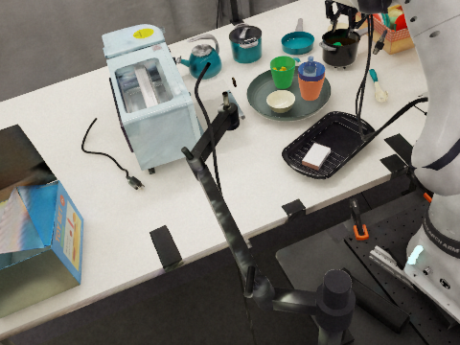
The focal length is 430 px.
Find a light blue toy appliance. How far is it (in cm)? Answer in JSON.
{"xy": [136, 57], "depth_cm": 124.5}
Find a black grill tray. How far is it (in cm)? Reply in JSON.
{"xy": [346, 147], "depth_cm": 115.6}
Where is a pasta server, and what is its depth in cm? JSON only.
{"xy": [385, 96], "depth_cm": 125.5}
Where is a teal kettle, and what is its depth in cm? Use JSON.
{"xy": [213, 70], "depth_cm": 144.0}
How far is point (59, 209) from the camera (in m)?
0.979
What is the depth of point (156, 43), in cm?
128.1
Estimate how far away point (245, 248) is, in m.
0.509
